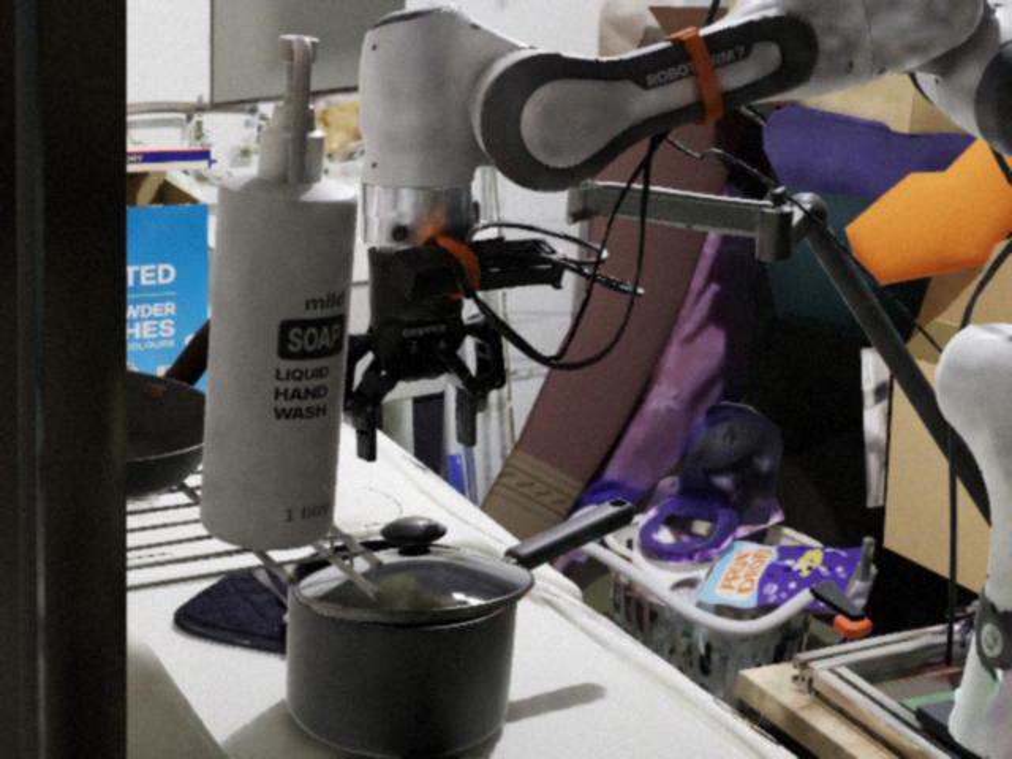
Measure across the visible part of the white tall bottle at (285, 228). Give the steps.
Physical size: about 29.0 cm
Opposite edges: (267, 549), (297, 36)
Apparent size = sqrt((297 - 267)^2 + (549 - 36)^2) = 514 px
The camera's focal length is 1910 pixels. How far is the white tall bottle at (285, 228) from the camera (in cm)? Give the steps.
Depth = focal length * physical size / apparent size = 1910 * 29.0 / 514 = 107.8 cm
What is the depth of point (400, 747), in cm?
150.0
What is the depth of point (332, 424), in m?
1.099
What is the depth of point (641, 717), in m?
1.613
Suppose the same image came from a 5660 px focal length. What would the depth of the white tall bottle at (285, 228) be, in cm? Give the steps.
Depth = focal length * physical size / apparent size = 5660 * 29.0 / 514 = 319.3 cm
